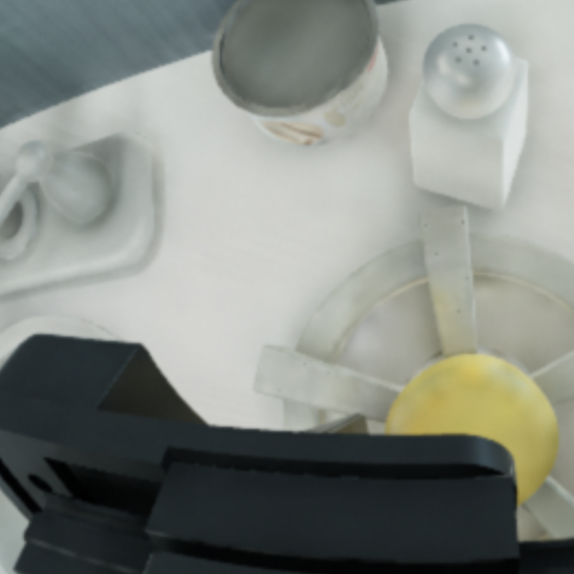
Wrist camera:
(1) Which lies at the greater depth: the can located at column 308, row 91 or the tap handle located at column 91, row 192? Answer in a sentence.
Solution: Of the can located at column 308, row 91 and the tap handle located at column 91, row 192, the more remote from the camera is the tap handle.
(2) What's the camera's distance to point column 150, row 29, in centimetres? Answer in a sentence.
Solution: Along the camera's viewing axis, point column 150, row 29 is 22.1 centimetres out.
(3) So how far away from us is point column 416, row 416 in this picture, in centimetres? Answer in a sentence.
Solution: Point column 416, row 416 sits 13.9 centimetres from the camera.
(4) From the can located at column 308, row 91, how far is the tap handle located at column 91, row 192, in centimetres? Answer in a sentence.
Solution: The Euclidean distance from the can located at column 308, row 91 to the tap handle located at column 91, row 192 measures 9.9 centimetres.
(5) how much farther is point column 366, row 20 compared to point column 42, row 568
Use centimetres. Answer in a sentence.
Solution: The difference in camera distance, point column 366, row 20 minus point column 42, row 568, is 13.0 centimetres.
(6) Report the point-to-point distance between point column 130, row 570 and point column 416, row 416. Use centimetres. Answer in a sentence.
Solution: The 3D distance between point column 130, row 570 and point column 416, row 416 comes to 10.5 centimetres.
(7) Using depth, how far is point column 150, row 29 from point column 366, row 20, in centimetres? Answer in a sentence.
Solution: The distance separating point column 150, row 29 and point column 366, row 20 is roughly 10.0 centimetres.
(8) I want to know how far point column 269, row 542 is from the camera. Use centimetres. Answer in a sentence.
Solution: Relative to the camera, point column 269, row 542 sits at a depth of 4.0 centimetres.
